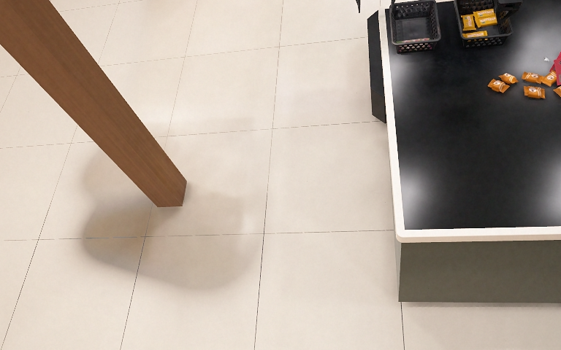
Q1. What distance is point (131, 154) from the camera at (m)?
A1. 1.99

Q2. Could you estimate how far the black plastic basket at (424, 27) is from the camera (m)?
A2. 1.61

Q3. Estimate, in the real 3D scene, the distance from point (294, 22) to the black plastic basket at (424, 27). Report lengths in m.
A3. 1.45

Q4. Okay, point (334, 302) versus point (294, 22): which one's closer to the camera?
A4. point (334, 302)

